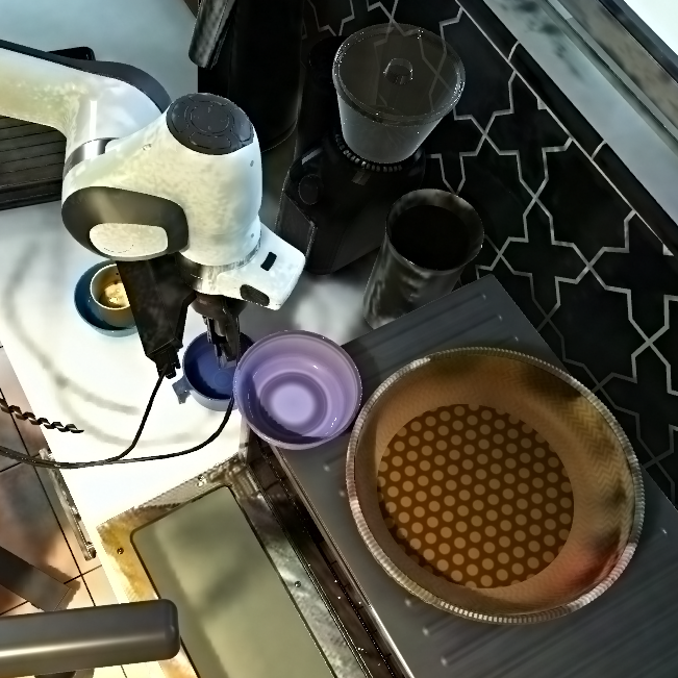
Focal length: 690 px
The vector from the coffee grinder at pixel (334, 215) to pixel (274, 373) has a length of 353 millimetres.
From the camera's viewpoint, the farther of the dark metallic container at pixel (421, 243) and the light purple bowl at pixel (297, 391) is the dark metallic container.
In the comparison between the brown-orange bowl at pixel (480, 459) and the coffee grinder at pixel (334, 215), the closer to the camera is the brown-orange bowl.
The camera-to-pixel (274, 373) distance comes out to 678 millimetres.
